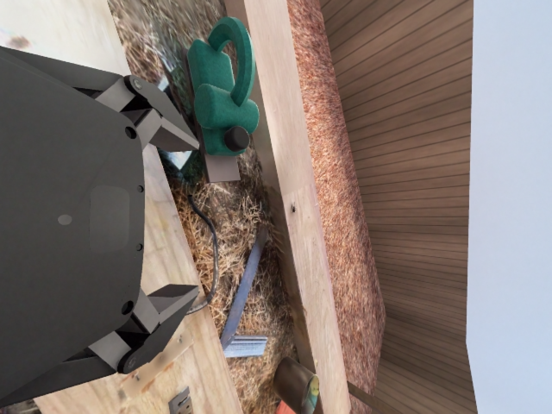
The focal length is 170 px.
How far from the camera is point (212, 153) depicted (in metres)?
0.341

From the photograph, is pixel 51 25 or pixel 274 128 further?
pixel 274 128

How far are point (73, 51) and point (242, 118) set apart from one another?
8.31 inches

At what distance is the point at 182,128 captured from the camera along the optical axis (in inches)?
4.59

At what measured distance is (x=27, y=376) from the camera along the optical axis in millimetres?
40

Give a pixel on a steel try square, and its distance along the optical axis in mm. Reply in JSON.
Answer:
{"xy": [245, 348], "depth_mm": 398}

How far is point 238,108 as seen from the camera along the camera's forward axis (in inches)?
12.14

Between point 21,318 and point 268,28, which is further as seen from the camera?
point 268,28

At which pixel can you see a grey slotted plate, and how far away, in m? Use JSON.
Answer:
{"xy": [172, 407], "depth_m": 0.241}

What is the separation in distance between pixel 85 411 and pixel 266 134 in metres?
0.502

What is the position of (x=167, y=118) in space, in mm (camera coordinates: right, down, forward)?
(-67, -55, 104)

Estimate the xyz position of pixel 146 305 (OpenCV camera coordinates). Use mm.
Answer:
(-66, 50, 86)

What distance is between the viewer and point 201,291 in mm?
280

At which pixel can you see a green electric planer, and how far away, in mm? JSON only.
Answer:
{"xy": [218, 136], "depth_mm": 319}

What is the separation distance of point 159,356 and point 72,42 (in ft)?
1.315

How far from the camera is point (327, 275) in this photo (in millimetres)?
595

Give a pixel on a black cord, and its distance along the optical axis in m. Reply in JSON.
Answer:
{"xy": [192, 207], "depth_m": 0.312}

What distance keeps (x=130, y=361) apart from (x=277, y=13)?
0.709 metres

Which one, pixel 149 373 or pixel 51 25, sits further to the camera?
pixel 149 373

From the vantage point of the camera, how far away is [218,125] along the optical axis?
0.304 metres

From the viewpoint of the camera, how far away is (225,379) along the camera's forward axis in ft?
1.003
